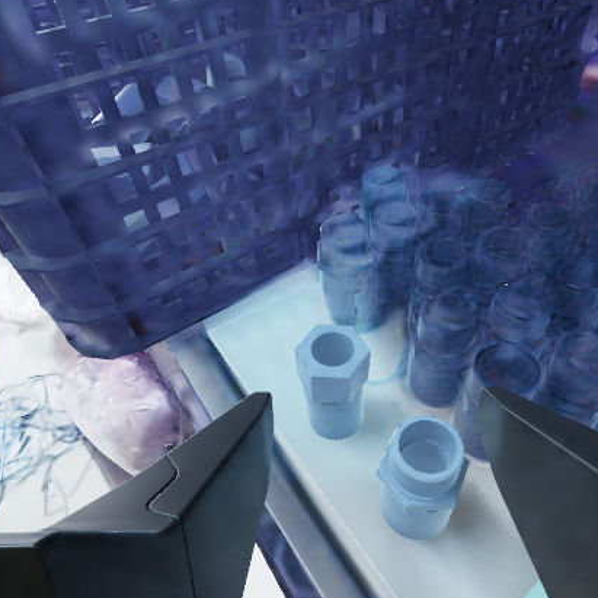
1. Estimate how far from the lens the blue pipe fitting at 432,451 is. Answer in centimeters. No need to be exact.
18cm
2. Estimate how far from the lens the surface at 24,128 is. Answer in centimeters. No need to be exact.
20cm
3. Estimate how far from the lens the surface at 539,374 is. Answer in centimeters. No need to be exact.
17cm
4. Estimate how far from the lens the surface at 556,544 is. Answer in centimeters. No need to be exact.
7cm
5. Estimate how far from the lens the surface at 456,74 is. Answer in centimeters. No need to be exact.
30cm
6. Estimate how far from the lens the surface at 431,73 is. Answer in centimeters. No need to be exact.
29cm
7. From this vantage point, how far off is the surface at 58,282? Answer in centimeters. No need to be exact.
25cm
